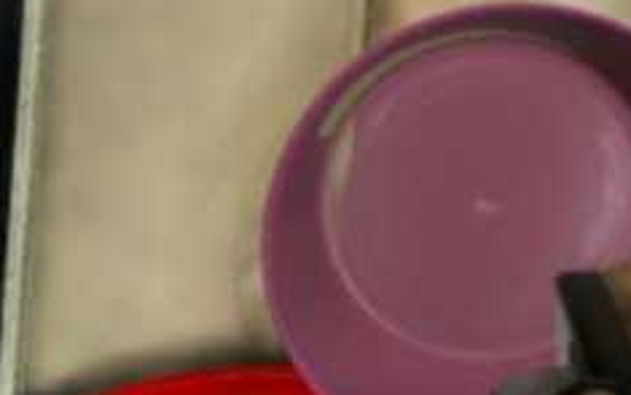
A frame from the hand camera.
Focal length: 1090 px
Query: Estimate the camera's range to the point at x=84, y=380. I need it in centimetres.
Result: 31.8 centimetres.
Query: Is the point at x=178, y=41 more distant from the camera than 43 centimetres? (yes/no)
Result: No.
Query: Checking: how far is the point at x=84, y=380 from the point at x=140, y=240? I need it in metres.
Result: 0.043 metres.
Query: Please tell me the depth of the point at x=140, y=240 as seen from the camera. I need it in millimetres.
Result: 308 millimetres.
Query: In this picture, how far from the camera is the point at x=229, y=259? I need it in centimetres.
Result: 31.0 centimetres.
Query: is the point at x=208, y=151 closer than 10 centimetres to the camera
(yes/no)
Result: No.
